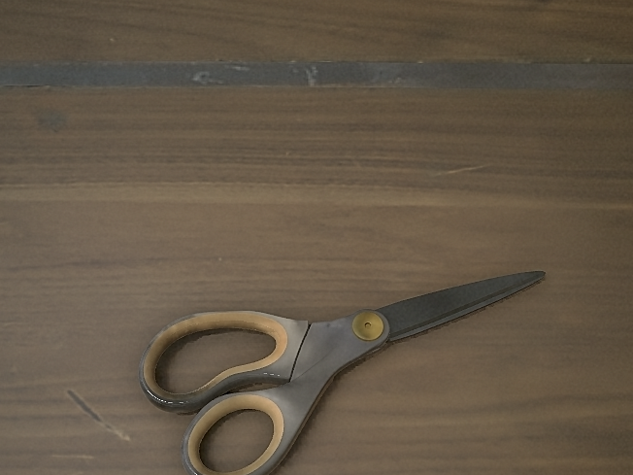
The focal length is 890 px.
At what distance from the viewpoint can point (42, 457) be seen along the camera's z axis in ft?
1.28

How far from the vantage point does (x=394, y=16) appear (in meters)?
0.53

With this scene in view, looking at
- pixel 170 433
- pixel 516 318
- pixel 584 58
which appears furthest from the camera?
pixel 584 58

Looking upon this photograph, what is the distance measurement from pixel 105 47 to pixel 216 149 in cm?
9.8

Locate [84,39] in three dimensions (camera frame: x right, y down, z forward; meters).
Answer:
(-0.134, -0.114, 0.517)

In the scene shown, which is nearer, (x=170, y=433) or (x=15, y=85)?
(x=170, y=433)

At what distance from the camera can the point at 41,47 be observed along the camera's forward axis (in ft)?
1.69

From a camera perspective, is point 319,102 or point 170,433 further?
point 319,102

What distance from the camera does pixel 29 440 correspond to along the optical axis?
0.40 m

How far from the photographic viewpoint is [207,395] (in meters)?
0.39

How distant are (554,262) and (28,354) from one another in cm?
25.9

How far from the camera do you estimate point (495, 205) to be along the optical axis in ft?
1.52

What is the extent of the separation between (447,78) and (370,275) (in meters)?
0.14

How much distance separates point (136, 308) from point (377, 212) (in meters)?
0.13

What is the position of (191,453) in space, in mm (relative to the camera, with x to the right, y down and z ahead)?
(-53, 92, 380)

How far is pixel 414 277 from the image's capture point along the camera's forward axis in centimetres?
44.0

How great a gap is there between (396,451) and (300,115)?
194mm

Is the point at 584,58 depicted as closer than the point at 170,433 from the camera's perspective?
No

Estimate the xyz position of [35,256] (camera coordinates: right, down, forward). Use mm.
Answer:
(-139, 10, 443)

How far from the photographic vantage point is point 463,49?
1.698ft

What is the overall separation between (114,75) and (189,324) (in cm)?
17.1

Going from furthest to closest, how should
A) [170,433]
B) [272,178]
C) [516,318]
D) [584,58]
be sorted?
1. [584,58]
2. [272,178]
3. [516,318]
4. [170,433]

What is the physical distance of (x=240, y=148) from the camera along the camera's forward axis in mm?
479
